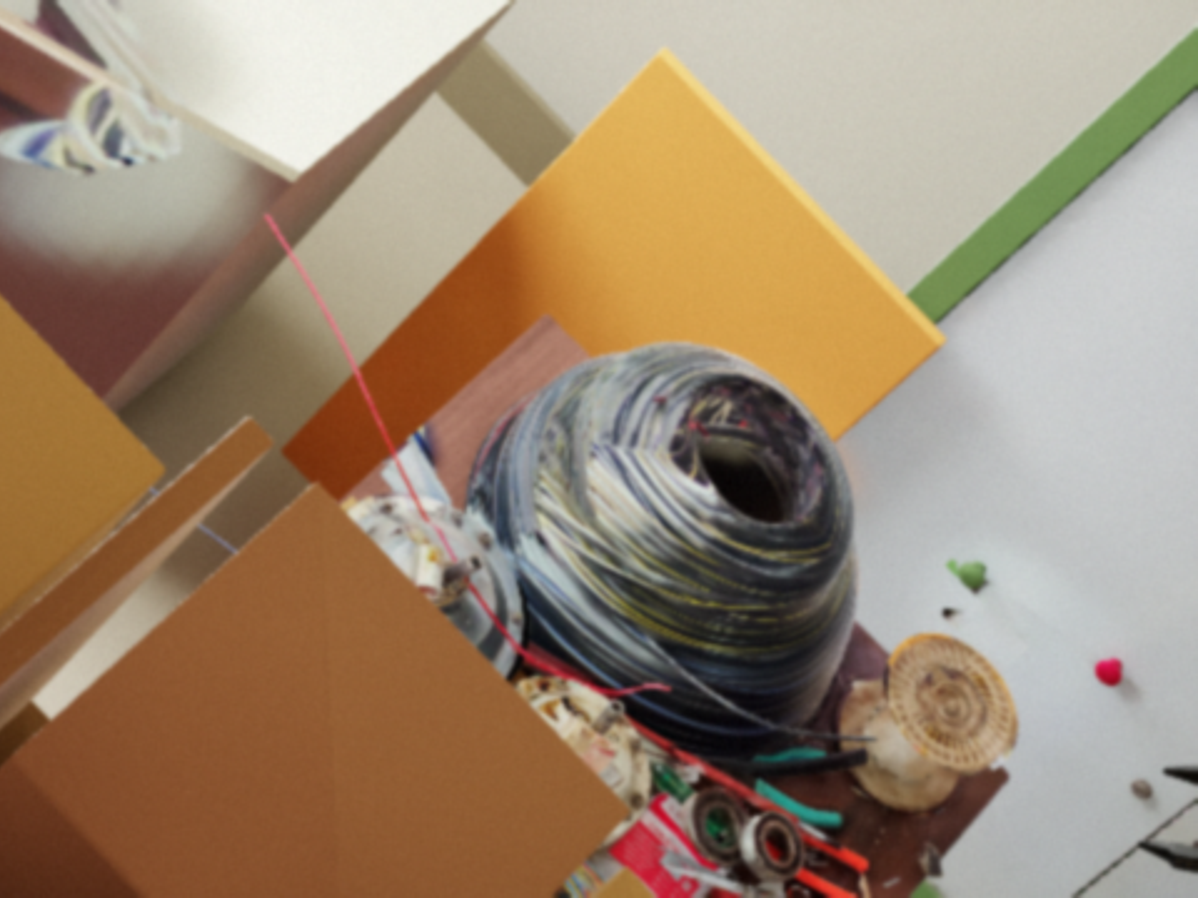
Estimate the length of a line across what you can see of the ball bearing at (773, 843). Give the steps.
Actual span ≈ 6.6 cm
Opposite edges: (773, 811), (773, 882)
Apparent span = 882 - 811 = 71 px
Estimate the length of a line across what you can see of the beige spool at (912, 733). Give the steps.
Actual span ≈ 16.9 cm
Opposite edges: (852, 780), (995, 669)
Apparent span = √((995 - 852)² + (780 - 669)²) = 181 px
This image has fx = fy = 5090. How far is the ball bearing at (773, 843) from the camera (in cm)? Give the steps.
Depth = focal length × actual span / apparent span = 5090 × 6.6 / 71 = 473.2 cm
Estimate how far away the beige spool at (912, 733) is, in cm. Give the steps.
Depth = focal length × actual span / apparent span = 5090 × 16.9 / 181 = 475.3 cm
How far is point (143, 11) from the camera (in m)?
5.02
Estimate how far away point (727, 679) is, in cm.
450.8
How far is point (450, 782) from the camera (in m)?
2.57
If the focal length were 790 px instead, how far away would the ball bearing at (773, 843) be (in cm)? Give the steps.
Depth = focal length × actual span / apparent span = 790 × 6.6 / 71 = 73.4 cm
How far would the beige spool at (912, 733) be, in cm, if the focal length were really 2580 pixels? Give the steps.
Depth = focal length × actual span / apparent span = 2580 × 16.9 / 181 = 240.9 cm
